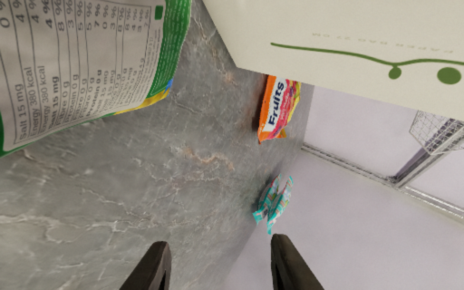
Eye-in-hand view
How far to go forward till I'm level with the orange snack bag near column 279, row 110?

0.306 m

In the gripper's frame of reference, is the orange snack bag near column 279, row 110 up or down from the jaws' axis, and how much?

down by 0.049 m

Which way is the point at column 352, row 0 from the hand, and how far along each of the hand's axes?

right by 0.074 m / up by 0.097 m / forward by 0.078 m

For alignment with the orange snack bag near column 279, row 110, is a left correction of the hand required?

no

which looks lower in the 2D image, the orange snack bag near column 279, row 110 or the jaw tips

the jaw tips

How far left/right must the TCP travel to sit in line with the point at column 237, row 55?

right by 0.021 m

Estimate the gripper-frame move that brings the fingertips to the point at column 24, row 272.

left by 0.136 m / down by 0.064 m / forward by 0.037 m

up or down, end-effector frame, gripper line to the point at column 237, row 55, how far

up by 0.055 m

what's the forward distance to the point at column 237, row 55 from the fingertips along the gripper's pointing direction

0.192 m

